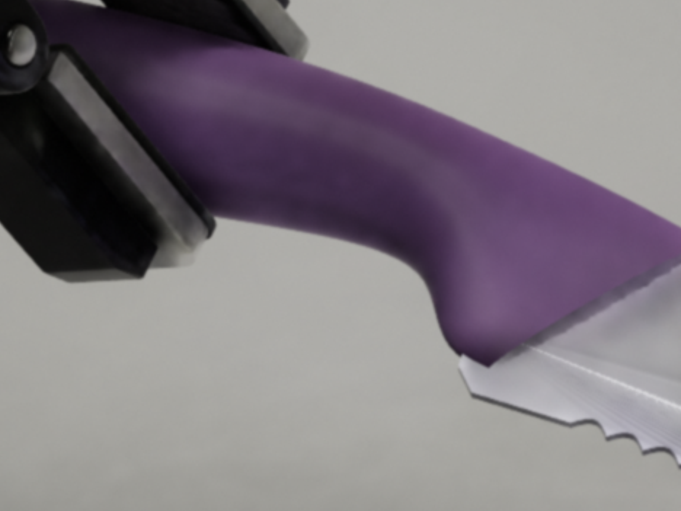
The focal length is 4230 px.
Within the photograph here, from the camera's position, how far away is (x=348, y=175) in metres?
0.548

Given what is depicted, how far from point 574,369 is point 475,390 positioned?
0.042 feet

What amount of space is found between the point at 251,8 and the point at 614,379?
0.072m

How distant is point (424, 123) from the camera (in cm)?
55.1

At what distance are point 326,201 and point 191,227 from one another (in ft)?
0.059

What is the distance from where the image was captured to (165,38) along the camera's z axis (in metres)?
0.559

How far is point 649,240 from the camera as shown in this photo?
54.5cm

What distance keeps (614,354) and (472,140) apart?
0.035 m

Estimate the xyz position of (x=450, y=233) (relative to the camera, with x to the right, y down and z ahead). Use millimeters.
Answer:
(14, -3, 543)

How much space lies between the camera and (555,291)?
0.540 metres

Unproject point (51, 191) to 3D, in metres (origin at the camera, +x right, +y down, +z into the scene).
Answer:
(-0.037, -0.008, 0.537)

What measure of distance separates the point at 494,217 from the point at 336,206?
0.021 meters

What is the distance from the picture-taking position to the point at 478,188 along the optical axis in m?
0.546

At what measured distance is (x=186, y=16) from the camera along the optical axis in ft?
1.850

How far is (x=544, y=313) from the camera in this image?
53.9cm

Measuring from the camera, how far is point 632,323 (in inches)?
21.25

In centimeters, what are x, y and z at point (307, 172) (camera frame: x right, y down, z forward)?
(-0.4, -1.1, 54.9)
